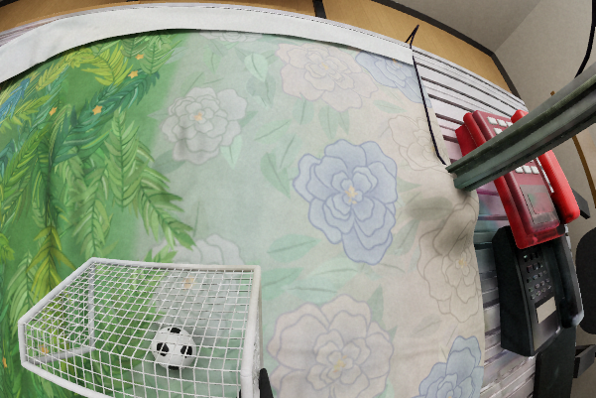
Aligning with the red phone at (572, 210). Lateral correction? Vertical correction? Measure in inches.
Right by 15.7 inches and up by 2.6 inches
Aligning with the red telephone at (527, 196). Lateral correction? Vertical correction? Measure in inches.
Right by 12.1 inches and up by 3.4 inches
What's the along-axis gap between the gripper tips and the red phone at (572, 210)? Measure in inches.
3.3 inches
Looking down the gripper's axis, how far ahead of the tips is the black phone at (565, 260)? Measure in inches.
4.1 inches
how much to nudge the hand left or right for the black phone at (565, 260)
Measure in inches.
Right by 16.9 inches
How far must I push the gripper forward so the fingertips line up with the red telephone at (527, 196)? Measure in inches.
4.3 inches
